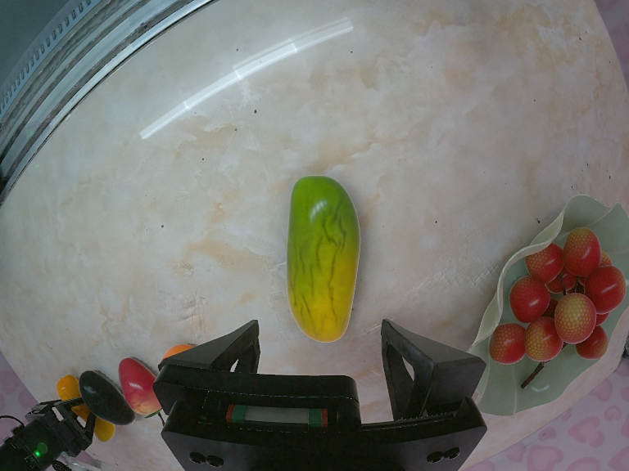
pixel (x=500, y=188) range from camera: 20.3 cm
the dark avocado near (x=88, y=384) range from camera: 23.7 cm
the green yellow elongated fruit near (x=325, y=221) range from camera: 17.3 cm
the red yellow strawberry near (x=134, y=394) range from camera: 22.4 cm
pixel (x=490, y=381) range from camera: 21.8 cm
